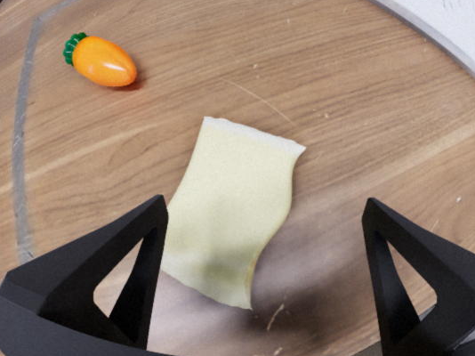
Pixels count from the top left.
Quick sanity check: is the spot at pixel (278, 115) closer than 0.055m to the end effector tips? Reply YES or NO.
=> NO
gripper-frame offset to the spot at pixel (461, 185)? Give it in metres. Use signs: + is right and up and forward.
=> 0.169, -0.047, 0.065
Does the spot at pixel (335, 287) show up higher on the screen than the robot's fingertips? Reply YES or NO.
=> NO
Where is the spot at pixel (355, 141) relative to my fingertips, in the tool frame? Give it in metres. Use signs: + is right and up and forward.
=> 0.069, -0.019, 0.093
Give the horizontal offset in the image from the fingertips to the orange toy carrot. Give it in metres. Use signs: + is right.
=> -0.146
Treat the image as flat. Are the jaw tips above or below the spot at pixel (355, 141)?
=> below
